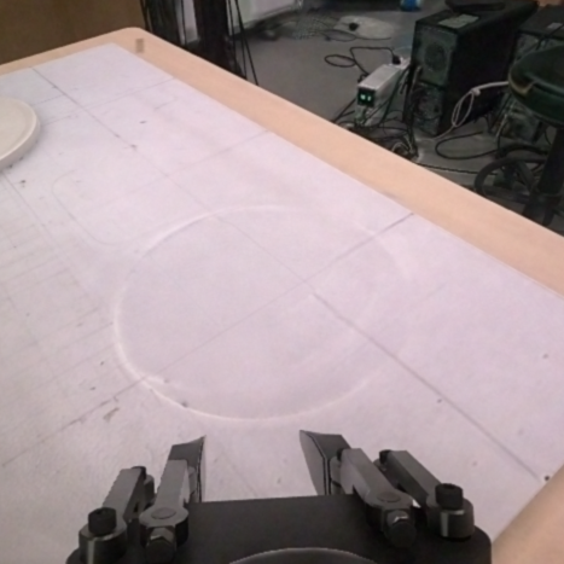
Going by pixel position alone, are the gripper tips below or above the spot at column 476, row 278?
below
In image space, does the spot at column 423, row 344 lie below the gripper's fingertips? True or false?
false
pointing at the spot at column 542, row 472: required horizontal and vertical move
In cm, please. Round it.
right: 16 centimeters, down: 3 centimeters
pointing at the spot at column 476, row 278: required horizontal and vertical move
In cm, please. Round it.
right: 17 centimeters, up: 7 centimeters
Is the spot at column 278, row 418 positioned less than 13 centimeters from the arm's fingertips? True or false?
true
